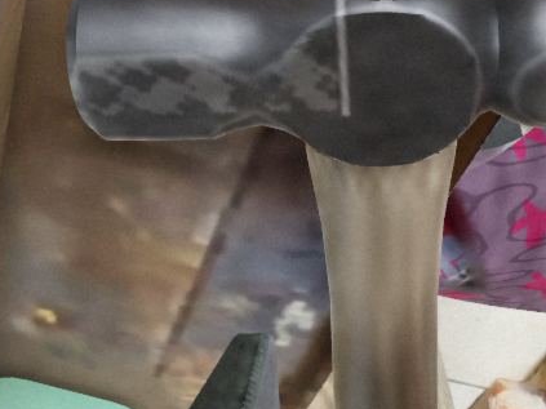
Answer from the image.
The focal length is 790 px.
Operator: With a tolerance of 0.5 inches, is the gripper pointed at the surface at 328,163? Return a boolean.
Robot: False
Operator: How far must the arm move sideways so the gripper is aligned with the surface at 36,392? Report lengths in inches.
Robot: 3.0 inches left.
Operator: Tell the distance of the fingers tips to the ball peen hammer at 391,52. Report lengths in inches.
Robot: 1.7 inches.
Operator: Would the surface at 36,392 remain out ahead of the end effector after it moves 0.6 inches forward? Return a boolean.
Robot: True
